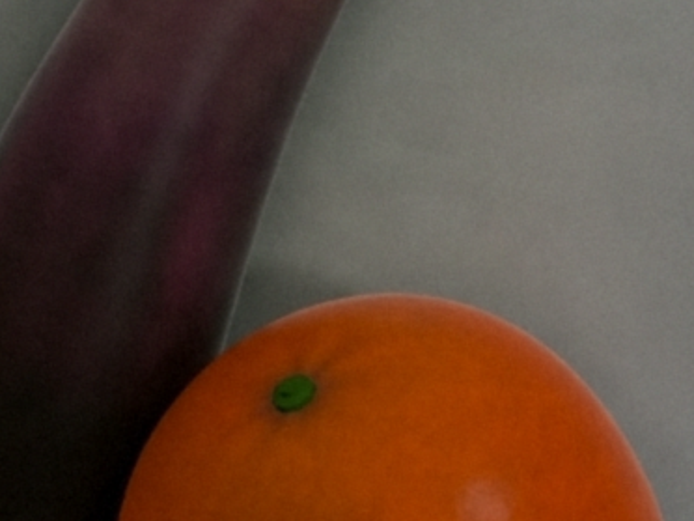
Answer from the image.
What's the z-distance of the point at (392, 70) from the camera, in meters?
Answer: Seen from the camera, the point at (392, 70) lies at a depth of 0.232m.
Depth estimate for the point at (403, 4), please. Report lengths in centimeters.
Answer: The point at (403, 4) lies at roughly 23.1cm from the camera.
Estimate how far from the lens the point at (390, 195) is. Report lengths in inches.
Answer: From where the picture was taken, the point at (390, 195) is about 9.3in away.
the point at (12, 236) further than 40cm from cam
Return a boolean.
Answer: False
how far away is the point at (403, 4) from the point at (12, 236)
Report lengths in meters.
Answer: From the point at (12, 236) to the point at (403, 4) it is 0.073m.
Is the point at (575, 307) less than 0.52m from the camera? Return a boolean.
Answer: True
